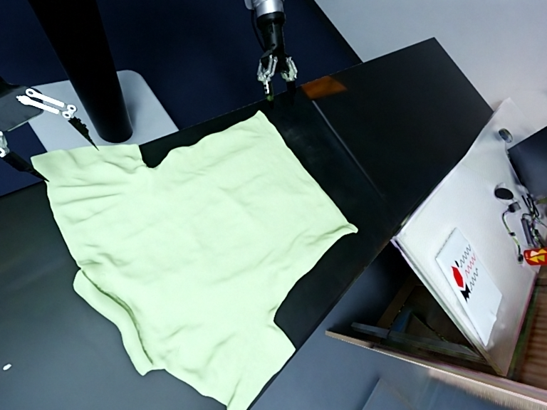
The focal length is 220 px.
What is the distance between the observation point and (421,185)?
2.850 ft

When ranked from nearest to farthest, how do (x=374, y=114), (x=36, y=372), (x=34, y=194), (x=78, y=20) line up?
(x=36, y=372) < (x=34, y=194) < (x=78, y=20) < (x=374, y=114)

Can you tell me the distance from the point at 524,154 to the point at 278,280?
5.032 feet

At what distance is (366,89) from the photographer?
0.927m

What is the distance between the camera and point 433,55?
1296 millimetres

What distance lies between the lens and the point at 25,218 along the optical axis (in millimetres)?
395

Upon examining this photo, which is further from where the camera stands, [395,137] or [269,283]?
[395,137]

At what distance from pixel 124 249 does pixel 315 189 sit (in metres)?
0.479

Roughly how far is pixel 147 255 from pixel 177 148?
24.4 cm

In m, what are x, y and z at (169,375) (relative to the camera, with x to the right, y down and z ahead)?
(-0.186, 0.306, 0.403)

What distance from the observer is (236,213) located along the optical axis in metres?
0.539

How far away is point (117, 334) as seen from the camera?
0.393 meters

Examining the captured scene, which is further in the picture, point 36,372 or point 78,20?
point 78,20

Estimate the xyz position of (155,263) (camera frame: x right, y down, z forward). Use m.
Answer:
(-0.234, 0.117, 0.445)

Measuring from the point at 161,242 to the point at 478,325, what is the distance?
3.277ft

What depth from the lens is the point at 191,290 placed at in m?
0.451

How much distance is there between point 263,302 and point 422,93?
1.240 m

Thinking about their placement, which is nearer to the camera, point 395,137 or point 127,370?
point 127,370

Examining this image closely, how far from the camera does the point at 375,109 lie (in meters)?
0.907

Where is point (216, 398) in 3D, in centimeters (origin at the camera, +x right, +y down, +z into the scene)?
(-10.6, 35.8, 41.5)

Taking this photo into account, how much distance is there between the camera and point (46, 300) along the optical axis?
1.223 feet

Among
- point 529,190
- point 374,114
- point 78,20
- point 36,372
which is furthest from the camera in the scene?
point 529,190

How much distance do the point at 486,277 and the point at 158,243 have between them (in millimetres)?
1102
